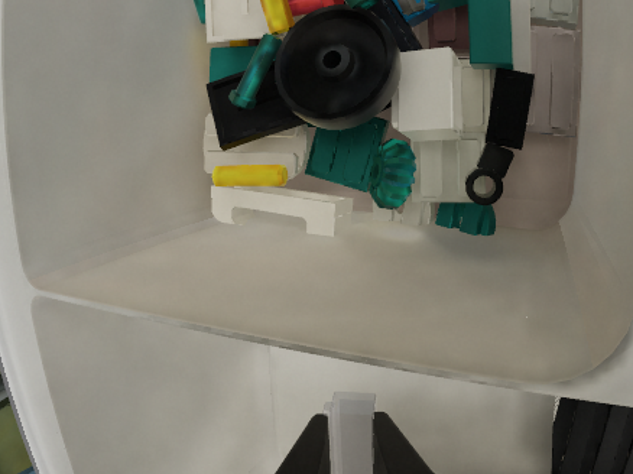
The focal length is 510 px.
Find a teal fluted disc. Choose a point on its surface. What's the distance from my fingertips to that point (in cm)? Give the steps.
Where the fingertips would meet: at (350, 432), depth ≈ 11.6 cm
Teal fluted disc: at (385, 177), depth ≈ 10.1 cm
Forward = object depth - fingertip depth = 10.1 - 11.6 = -1.5 cm
Right of the fingertips ≈ 0.7 cm
Down from the fingertips ≈ -5.6 cm
Distance = sqrt(forward^2 + right^2 + down^2) = sqrt((-1.5)^2 + 0.7^2 + (-5.6)^2) = 5.8 cm
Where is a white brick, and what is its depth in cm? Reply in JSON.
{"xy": [427, 111], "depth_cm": 8.8}
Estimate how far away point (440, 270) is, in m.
0.085
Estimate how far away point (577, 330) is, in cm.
5.8
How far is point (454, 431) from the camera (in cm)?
14.1
